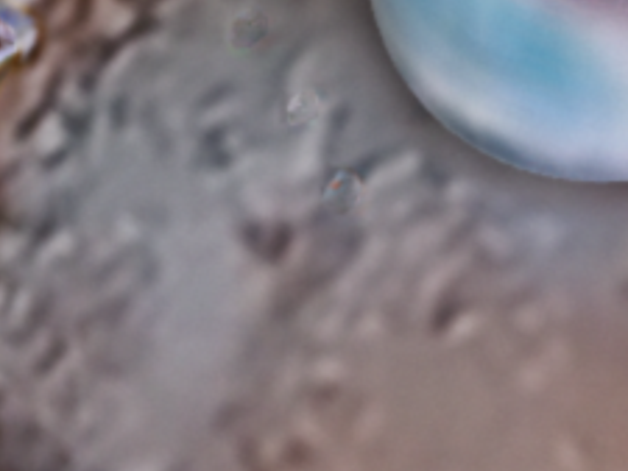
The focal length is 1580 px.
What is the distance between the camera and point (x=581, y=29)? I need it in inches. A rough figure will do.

around 17 inches

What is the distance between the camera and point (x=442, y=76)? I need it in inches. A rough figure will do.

around 20 inches

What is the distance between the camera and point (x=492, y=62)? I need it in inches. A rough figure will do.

around 19 inches

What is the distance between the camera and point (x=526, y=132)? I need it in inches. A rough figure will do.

around 20 inches

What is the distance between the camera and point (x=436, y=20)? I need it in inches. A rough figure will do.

around 19 inches

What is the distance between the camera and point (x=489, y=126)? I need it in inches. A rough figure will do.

around 21 inches

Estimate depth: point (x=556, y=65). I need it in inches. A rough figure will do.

around 18 inches

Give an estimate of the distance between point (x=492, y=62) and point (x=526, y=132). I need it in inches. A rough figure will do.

around 2 inches

